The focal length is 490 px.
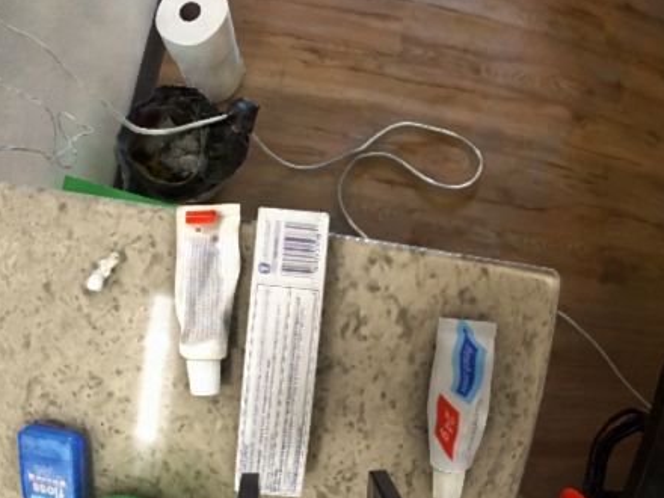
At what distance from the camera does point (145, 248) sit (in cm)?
25.5

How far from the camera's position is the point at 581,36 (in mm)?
1209

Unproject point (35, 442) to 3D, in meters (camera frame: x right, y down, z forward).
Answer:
(-0.164, 0.112, 0.227)

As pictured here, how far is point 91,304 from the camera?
0.822 feet

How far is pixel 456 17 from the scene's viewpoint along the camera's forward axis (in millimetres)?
1176

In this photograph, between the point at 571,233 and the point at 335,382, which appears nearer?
the point at 335,382

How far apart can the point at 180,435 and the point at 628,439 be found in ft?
4.551

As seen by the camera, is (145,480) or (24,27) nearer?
(145,480)

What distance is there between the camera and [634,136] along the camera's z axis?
47.60 inches

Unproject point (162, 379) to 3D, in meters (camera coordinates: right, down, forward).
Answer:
(-0.092, 0.072, 0.252)

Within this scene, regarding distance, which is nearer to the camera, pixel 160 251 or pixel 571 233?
pixel 160 251

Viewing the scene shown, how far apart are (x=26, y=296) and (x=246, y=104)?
0.684 m

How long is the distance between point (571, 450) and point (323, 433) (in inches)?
46.99

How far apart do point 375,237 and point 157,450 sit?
0.912 meters

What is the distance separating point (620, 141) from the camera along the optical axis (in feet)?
3.948

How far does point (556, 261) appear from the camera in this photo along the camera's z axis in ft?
3.832

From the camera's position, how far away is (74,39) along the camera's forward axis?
67.5 cm
